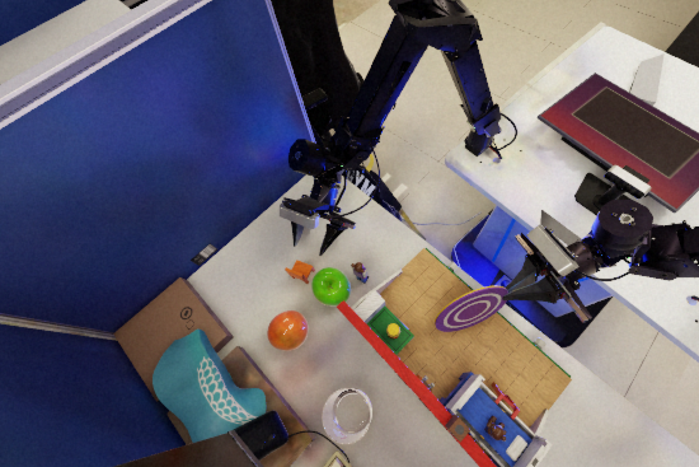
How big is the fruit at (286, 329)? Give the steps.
True size ≈ 7.3 cm
Endpoints: (274, 317), (301, 344)
Apparent size = √((301 - 274)² + (344 - 317)²) = 38 px
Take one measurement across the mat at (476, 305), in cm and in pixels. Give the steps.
True size ≈ 12.8 cm
Endpoints: (436, 326), (506, 291)
Apparent size = √((506 - 436)² + (326 - 291)²) = 78 px
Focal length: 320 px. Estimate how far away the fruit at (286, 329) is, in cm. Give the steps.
Depth = focal length · true size / apparent size = 320 · 7.3 / 38 = 61.5 cm
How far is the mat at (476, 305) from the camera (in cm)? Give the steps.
Depth = focal length · true size / apparent size = 320 · 12.8 / 78 = 52.5 cm
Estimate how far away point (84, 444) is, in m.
0.42
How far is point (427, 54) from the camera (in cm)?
205.9
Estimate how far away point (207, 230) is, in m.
0.68
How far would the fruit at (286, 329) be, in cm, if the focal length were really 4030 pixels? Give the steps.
Depth = focal length · true size / apparent size = 4030 · 7.3 / 38 = 774.2 cm
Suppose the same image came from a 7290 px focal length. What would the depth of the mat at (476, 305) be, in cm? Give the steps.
Depth = focal length · true size / apparent size = 7290 · 12.8 / 78 = 1196.3 cm
